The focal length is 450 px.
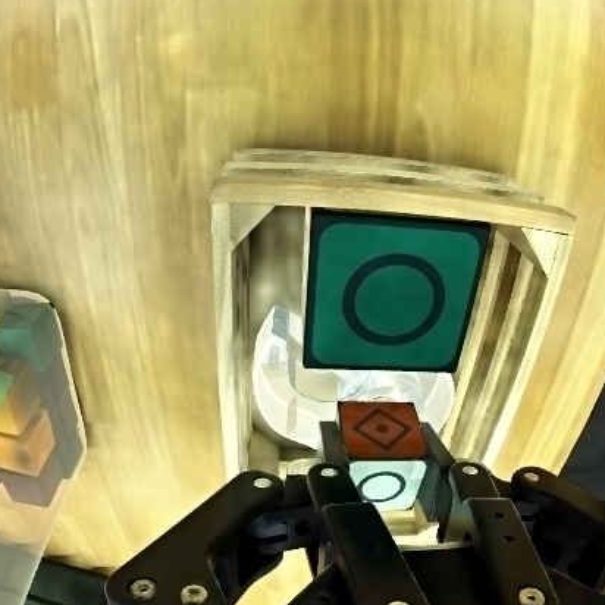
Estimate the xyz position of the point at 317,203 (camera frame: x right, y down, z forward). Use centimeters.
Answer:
(0.4, -2.7, 12.0)

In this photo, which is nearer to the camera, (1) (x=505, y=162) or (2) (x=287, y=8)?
(2) (x=287, y=8)

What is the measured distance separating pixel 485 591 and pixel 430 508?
5.8cm

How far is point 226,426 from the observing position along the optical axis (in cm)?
15.5

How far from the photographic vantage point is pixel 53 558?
1.012 feet

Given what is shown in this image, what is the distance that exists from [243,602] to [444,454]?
30.7 centimetres

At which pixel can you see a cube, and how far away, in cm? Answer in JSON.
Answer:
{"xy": [370, 451], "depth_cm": 13.9}

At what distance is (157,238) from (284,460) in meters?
0.13

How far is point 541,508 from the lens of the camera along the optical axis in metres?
0.11

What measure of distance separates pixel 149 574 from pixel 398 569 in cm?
4.7

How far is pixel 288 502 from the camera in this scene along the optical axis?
111 mm

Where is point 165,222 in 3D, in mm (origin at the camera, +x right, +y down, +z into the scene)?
(-57, -35, 182)

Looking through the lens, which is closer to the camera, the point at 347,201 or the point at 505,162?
the point at 347,201

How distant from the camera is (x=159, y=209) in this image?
179 mm

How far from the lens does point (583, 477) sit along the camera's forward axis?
4.297ft

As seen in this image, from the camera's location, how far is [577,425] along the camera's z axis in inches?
9.29

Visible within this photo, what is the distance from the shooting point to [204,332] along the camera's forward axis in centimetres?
20.6

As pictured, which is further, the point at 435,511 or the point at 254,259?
the point at 254,259
